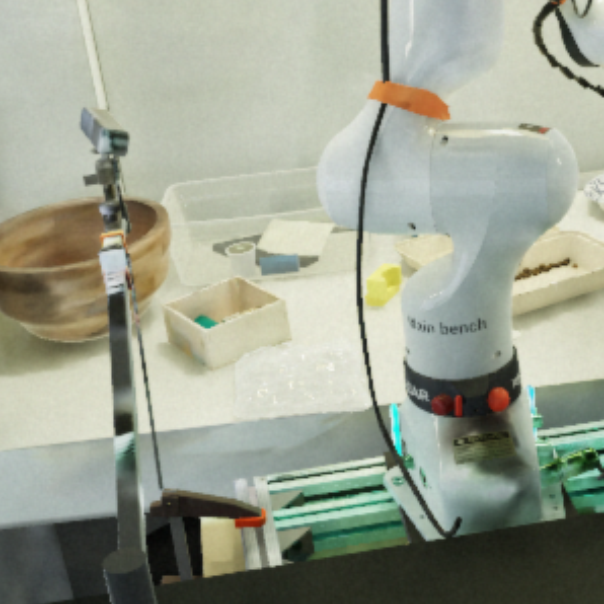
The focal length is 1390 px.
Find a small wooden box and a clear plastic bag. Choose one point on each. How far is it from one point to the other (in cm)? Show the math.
Small wooden box: pixel (213, 347), depth ≈ 192.4 cm
Clear plastic bag: pixel (284, 375), depth ≈ 179.4 cm
Gap in the image plane ≈ 10.1 cm
Depth gap = 192.4 - 179.4 = 13.0 cm
Distance = √(gap in the image plane² + depth gap²) = √(10.1² + 13.0²) = 16.5 cm
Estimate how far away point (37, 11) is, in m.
2.230
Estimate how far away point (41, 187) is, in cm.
236.2
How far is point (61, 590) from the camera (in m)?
2.634
